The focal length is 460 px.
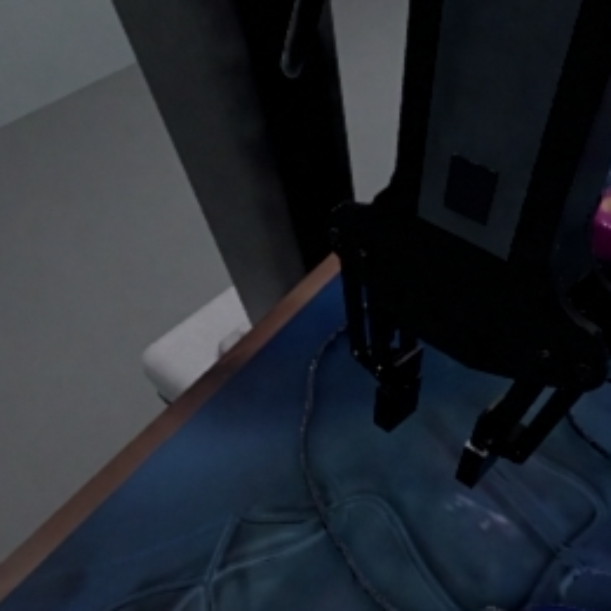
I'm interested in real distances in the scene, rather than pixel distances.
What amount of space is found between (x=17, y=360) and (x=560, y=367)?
5.418 ft

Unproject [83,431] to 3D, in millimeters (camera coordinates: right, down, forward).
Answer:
(-523, 347, 1308)

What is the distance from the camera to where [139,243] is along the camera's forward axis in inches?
72.94

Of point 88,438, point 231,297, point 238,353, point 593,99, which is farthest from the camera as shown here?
point 88,438

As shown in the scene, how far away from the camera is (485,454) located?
0.137 metres

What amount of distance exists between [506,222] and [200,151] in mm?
621

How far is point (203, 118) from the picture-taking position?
2.112 feet

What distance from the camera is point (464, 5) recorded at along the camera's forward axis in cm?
9.8

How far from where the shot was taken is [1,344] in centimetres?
159.6

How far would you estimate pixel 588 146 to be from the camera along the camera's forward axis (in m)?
0.088

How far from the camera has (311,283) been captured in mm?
408

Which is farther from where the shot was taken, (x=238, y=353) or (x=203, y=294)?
(x=203, y=294)

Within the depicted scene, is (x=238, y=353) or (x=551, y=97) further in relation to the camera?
(x=238, y=353)

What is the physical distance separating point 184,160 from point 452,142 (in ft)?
2.165

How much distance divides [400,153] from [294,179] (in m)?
0.561

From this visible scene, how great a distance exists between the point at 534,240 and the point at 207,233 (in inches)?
69.96

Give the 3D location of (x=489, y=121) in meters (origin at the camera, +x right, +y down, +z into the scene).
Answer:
(0.038, -0.034, 0.100)

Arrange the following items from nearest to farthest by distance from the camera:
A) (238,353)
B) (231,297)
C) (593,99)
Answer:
1. (593,99)
2. (238,353)
3. (231,297)

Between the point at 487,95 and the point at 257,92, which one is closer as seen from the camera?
the point at 487,95

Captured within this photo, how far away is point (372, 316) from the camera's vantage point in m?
0.154

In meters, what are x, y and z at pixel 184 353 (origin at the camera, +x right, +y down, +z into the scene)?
(-0.208, 0.116, 0.996)

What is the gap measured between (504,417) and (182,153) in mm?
662

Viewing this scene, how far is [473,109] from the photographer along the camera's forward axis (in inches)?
4.01
